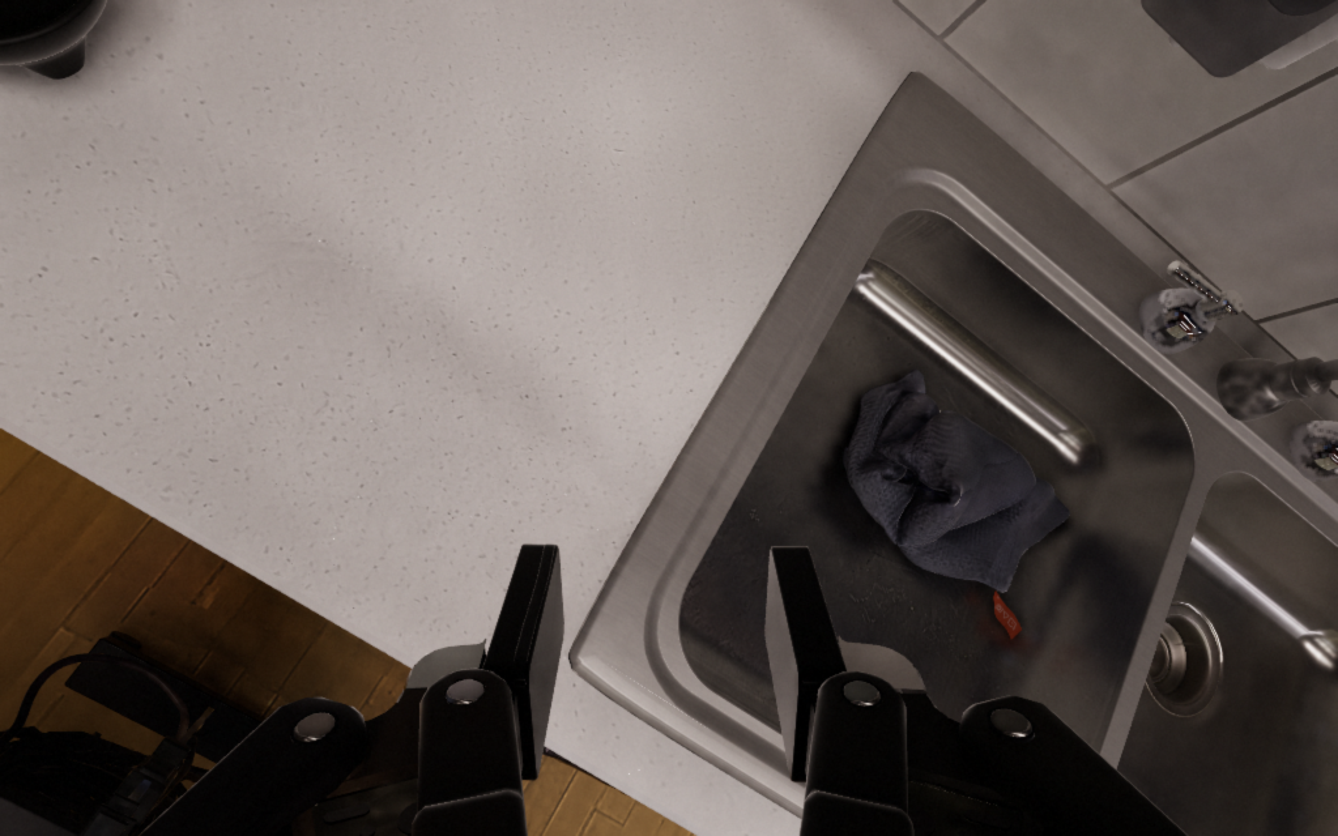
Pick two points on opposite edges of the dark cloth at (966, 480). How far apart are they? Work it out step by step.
True size ~ 14.3 cm
Endpoints: (905, 557), (1001, 439)
Size in pixels = sqrt((1001 - 905)**2 + (557 - 439)**2) = 152 px
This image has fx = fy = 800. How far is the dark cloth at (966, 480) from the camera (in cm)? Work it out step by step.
Distance from the camera = focal length * true size / size in pixels = 800 * 14.3 / 152 = 75.3 cm
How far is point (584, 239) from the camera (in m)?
0.535
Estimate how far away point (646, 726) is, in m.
0.495
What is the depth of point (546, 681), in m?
0.134
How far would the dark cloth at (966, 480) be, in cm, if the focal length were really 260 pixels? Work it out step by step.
Distance from the camera = focal length * true size / size in pixels = 260 * 14.3 / 152 = 24.5 cm
